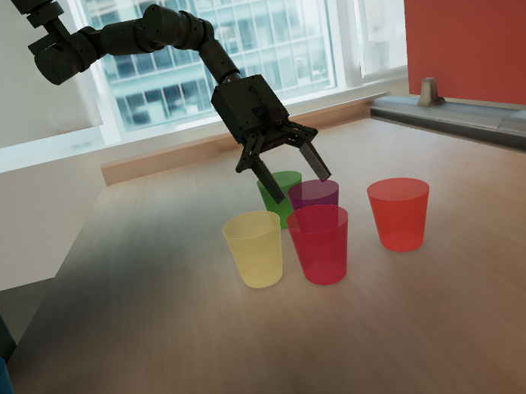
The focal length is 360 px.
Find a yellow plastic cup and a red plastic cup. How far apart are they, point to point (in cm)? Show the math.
Yellow plastic cup: pixel (263, 249), depth ~ 45.0 cm
Red plastic cup: pixel (329, 225), depth ~ 48.9 cm
Offset across the image ~ 9.4 cm
Depth offset = 48.9 - 45.0 = 3.9 cm
Straight-line distance = sqrt(offset across the image**2 + depth offset**2) = sqrt(9.4**2 + 3.9**2) = 10.2 cm
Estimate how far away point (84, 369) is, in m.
0.407
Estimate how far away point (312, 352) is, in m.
0.362
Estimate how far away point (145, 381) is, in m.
0.373
